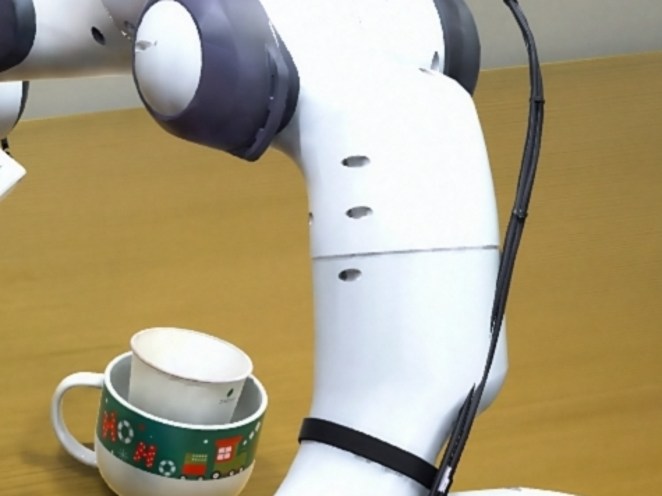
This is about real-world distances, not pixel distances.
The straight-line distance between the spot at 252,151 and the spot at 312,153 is 0.1 ft.
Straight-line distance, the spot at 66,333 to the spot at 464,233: 3.7 ft.
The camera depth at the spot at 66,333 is 14.1 ft.
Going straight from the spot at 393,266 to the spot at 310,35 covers 0.5 ft.
